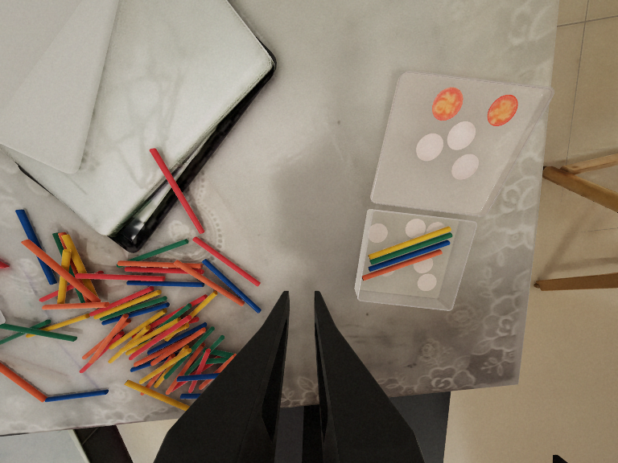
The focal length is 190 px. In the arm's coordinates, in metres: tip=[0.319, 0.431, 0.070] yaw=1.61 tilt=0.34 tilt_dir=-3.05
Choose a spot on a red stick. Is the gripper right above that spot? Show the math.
Red stick: pixel (222, 257)
Where the gripper would land: (305, 260)
Offset right in the image ~ -0.078 m
Offset up in the image ~ 0.004 m
Image right, in the arm's axes = (cos(yaw), sin(yaw)) = (cos(1.61), sin(1.61)) = (-0.039, 0.999)
Image up, in the arm's axes = (-sin(yaw), cos(yaw)) = (-0.999, -0.039)
Move = offset right * image right + offset up * image up = -0.078 * (-0.039, 0.999) + 0.004 * (-0.999, -0.039) = (-0.001, -0.078) m
New position = tip + move = (0.319, 0.431) + (-0.001, -0.078) = (0.318, 0.353) m
Length of the move = sqrt((-0.001)**2 + (-0.078)**2) = 0.078 m
Lined up (within 0.02 m)? 0.078 >= 0.02, so no
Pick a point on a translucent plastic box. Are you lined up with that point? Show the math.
Translucent plastic box: pixel (453, 133)
Where the gripper would land: (305, 260)
Offset right in the image ~ 0.106 m
Offset up in the image ~ 0.107 m
Image right, in the arm's axes = (cos(yaw), sin(yaw)) = (cos(1.61), sin(1.61)) = (-0.039, 0.999)
Image up, in the arm's axes = (-sin(yaw), cos(yaw)) = (-0.999, -0.039)
Move = offset right * image right + offset up * image up = 0.106 * (-0.039, 0.999) + 0.107 * (-0.999, -0.039) = (-0.111, 0.102) m
New position = tip + move = (0.319, 0.431) + (-0.111, 0.102) = (0.208, 0.533) m
Length of the move = sqrt((-0.111)**2 + 0.102**2) = 0.151 m
Lined up (within 0.02 m)? 0.151 >= 0.02, so no
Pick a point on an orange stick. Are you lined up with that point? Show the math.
Orange stick: pixel (47, 257)
Where the gripper would land: (305, 260)
Offset right in the image ~ -0.225 m
Offset up in the image ~ 0.008 m
Image right, in the arm's axes = (cos(yaw), sin(yaw)) = (cos(1.61), sin(1.61)) = (-0.039, 0.999)
Image up, in the arm's axes = (-sin(yaw), cos(yaw)) = (-0.999, -0.039)
Move = offset right * image right + offset up * image up = -0.225 * (-0.039, 0.999) + 0.008 * (-0.999, -0.039) = (0.001, -0.225) m
New position = tip + move = (0.319, 0.431) + (0.001, -0.225) = (0.320, 0.206) m
Length of the move = sqrt(0.001**2 + (-0.225)**2) = 0.225 m
Lined up (within 0.02 m)? 0.225 >= 0.02, so no
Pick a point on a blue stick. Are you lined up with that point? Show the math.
Blue stick: pixel (182, 336)
Where the gripper would land: (305, 260)
Offset right in the image ~ -0.128 m
Offset up in the image ~ -0.083 m
Image right, in the arm's axes = (cos(yaw), sin(yaw)) = (cos(1.61), sin(1.61)) = (-0.039, 0.999)
Image up, in the arm's axes = (-sin(yaw), cos(yaw)) = (-0.999, -0.039)
Move = offset right * image right + offset up * image up = -0.128 * (-0.039, 0.999) + (-0.083) * (-0.999, -0.039) = (0.088, -0.125) m
New position = tip + move = (0.319, 0.431) + (0.088, -0.125) = (0.407, 0.306) m
Length of the move = sqrt(0.088**2 + (-0.125)**2) = 0.153 m
Lined up (within 0.02 m)? 0.153 >= 0.02, so no
